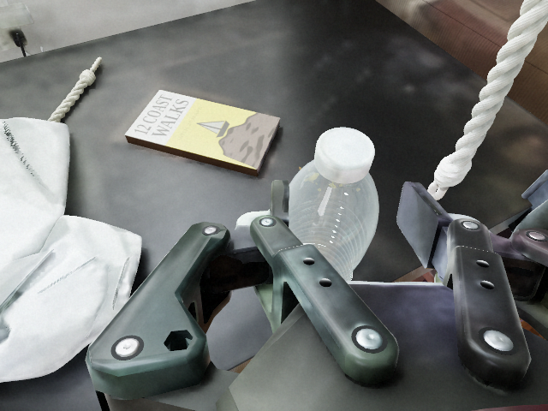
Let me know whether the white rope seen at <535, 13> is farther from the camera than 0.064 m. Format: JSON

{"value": true}

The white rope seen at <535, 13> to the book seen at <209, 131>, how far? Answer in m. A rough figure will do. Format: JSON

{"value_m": 0.35}

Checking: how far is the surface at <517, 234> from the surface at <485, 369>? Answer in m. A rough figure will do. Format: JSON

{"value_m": 0.07}

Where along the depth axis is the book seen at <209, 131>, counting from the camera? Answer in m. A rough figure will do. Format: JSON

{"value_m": 0.45}

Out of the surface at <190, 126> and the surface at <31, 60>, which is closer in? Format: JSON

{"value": "surface at <190, 126>"}

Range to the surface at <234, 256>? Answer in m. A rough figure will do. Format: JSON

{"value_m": 0.12}

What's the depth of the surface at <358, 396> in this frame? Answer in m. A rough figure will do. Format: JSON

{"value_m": 0.07}

